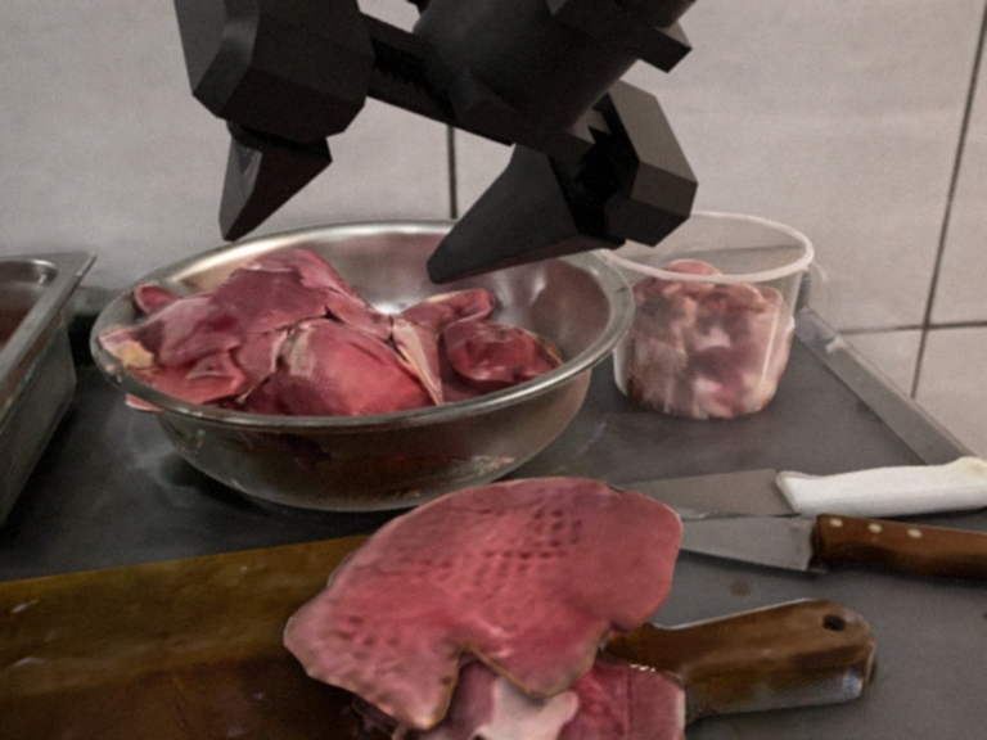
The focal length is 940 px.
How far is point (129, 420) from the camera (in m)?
0.677
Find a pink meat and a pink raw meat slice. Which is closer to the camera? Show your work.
Pink meat: at (775, 373), depth ≈ 66.0 cm
Pink raw meat slice: at (550, 599), depth ≈ 39.6 cm
Depths: 39.6 < 66.0
Closer: pink raw meat slice
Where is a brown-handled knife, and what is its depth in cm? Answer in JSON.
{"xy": [900, 547], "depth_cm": 49.8}
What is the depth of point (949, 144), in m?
0.802
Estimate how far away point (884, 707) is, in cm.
42.1
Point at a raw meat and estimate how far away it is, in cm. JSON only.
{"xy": [405, 338], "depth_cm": 60.0}
